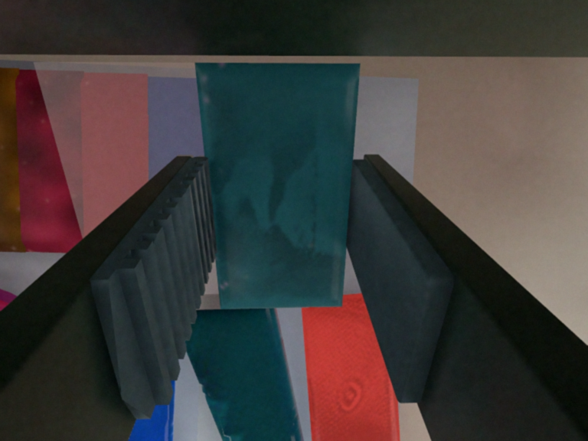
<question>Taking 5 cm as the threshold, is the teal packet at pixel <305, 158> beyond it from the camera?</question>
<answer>Yep.</answer>
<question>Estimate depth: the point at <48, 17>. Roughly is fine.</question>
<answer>Approximately 5 cm.</answer>
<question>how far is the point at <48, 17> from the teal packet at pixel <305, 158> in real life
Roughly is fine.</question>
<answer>Approximately 5 cm.</answer>
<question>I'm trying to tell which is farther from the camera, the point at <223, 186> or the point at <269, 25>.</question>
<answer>The point at <223, 186>.</answer>
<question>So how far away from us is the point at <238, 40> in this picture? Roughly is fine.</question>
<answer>Approximately 6 cm.</answer>
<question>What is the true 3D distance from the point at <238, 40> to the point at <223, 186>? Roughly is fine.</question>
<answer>Approximately 3 cm.</answer>
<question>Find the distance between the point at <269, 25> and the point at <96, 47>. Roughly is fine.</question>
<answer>Approximately 3 cm.</answer>
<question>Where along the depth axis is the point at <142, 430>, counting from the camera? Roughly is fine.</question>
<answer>Approximately 12 cm.</answer>
